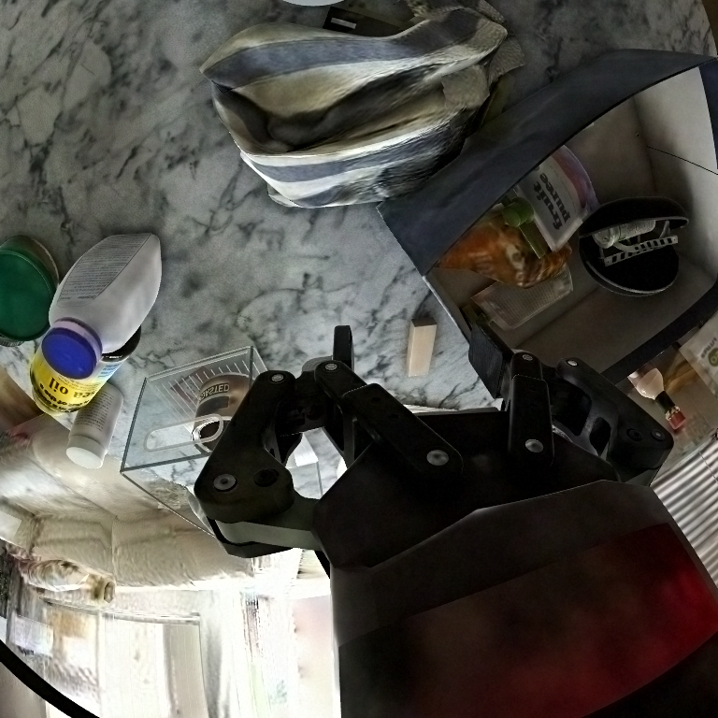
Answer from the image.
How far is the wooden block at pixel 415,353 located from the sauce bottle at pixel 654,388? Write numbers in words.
Three hundred ninety-one millimetres
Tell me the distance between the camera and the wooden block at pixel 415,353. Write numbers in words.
Three hundred eighty-three millimetres
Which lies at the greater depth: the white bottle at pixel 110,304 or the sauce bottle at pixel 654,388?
The sauce bottle
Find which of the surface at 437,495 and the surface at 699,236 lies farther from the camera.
The surface at 699,236
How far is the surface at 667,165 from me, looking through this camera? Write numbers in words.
Two hundred thirty-one millimetres
